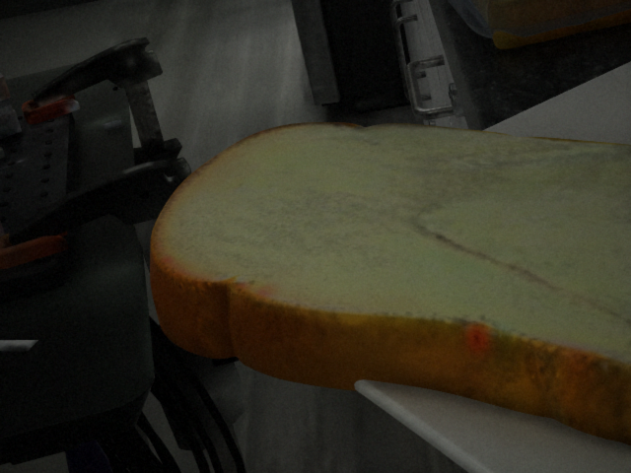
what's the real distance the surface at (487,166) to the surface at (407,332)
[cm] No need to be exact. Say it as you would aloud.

Eight centimetres.

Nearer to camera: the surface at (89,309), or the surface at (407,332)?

The surface at (407,332).

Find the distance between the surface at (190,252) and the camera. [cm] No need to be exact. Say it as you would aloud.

Twenty-eight centimetres.

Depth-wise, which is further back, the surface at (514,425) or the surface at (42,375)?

The surface at (42,375).

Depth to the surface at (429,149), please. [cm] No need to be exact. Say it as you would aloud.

Thirty-two centimetres.

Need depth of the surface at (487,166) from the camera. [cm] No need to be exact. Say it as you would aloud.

Thirty-one centimetres.

